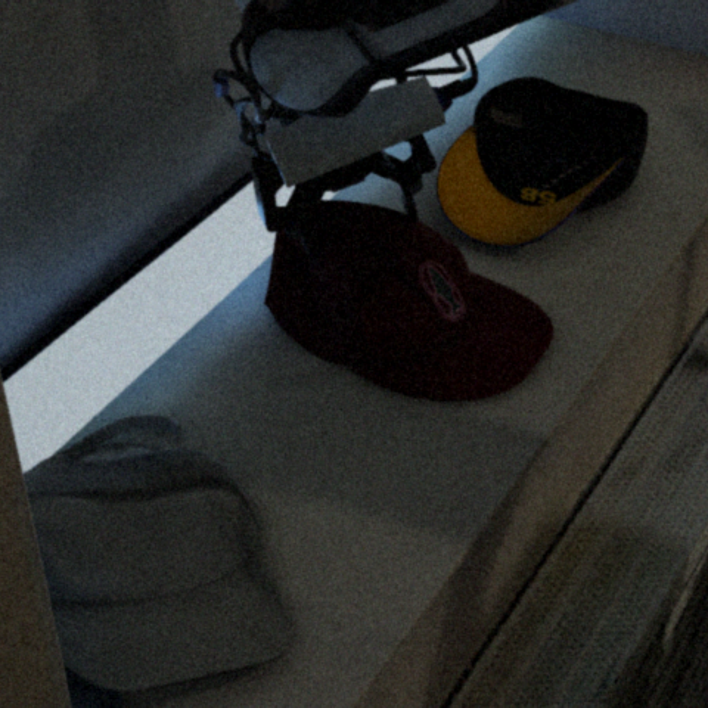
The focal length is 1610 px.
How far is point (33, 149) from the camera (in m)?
1.240
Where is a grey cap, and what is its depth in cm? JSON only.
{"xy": [182, 605], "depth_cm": 112.8}
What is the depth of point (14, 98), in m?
1.200
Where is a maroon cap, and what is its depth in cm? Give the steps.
Pixel: (468, 323)
Edges: (274, 242), (530, 370)
Apparent size = sqrt((530 - 274)^2 + (370 - 242)^2) = 286 px
Actual size: about 25.6 cm
Depth = focal length * actual size / apparent size = 1610 * 25.6 / 286 = 144.1 cm
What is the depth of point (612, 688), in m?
1.354
